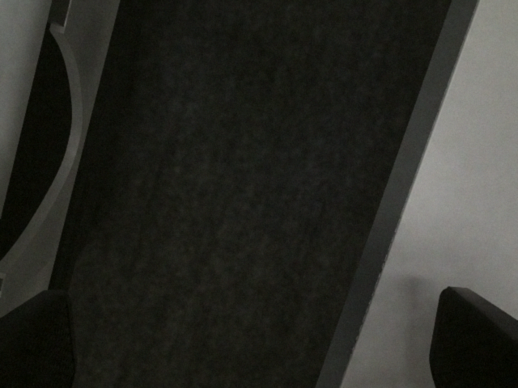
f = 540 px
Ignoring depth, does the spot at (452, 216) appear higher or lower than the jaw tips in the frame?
higher
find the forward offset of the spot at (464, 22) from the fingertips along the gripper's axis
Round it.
about 0.04 m
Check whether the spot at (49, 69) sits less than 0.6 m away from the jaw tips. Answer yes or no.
yes
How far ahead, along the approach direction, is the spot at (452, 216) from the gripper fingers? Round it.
about 0.03 m
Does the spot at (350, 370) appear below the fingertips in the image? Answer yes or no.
yes
